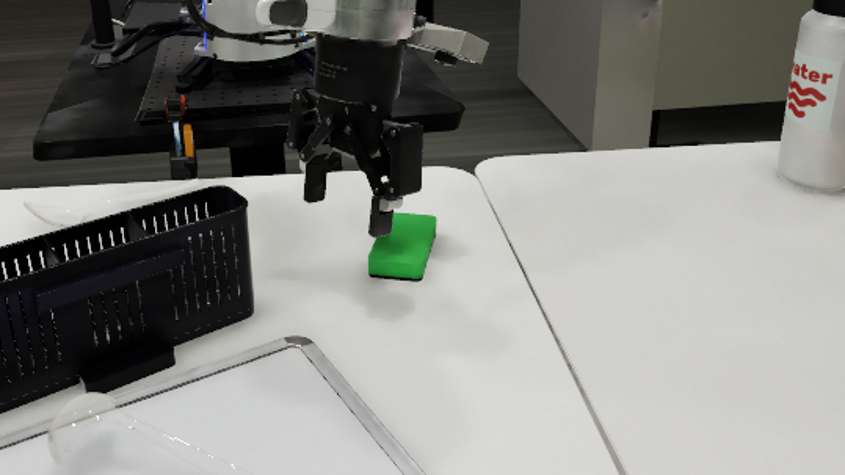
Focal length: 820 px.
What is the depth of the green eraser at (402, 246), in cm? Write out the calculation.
Physical span: about 5.8 cm
Endpoints: (373, 243), (430, 249)
Apparent span = sqrt((430 - 373)^2 + (249 - 243)^2) = 57 px
Depth = focal length * physical span / apparent span = 820 * 5.8 / 57 = 83.4 cm
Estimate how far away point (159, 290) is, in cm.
69.2
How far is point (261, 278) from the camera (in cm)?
81.9
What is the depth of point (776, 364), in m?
0.668
